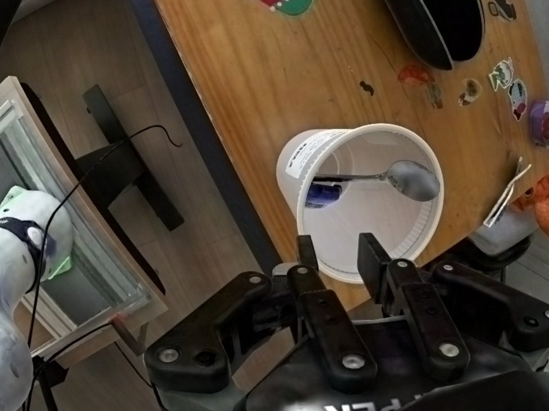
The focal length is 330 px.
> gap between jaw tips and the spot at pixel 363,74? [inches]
9.3 inches
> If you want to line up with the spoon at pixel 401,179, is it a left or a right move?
right
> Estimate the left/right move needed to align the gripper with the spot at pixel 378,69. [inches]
right by 3.3 inches
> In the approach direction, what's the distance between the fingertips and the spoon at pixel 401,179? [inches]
3.7 inches
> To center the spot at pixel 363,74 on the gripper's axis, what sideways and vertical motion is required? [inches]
right by 2.6 inches, up by 4.5 inches
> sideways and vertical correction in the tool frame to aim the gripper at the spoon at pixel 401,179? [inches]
right by 2.9 inches, up by 0.7 inches
